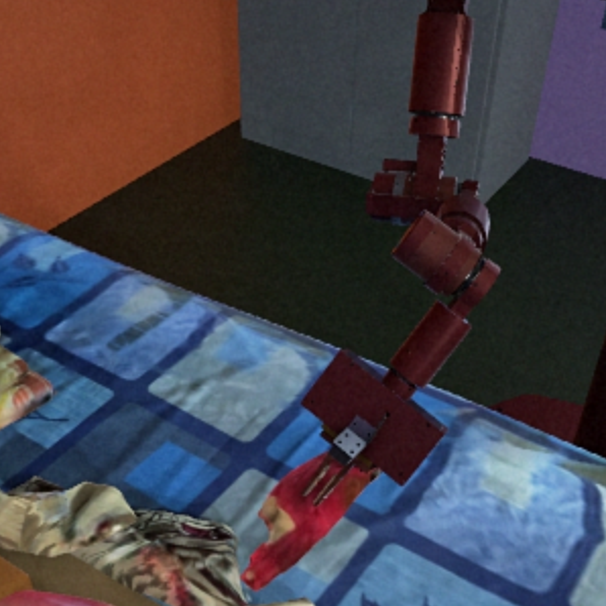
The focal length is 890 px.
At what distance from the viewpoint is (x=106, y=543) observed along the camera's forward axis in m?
1.016

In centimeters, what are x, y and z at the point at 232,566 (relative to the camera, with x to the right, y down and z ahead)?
(-7.8, 29.3, 97.8)

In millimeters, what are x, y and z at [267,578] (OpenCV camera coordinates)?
(-38, 296, 940)

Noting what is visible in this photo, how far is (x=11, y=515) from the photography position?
1016mm

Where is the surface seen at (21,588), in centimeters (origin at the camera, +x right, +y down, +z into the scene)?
(-29.0, 29.5, 91.4)

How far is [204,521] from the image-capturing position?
1050mm

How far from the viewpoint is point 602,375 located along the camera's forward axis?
1.405m

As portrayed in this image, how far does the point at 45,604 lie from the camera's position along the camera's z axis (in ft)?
2.900

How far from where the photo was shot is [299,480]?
0.998 metres

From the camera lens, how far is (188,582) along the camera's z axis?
950mm

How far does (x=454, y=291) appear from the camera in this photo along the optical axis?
92.9 centimetres

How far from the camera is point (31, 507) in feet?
3.362
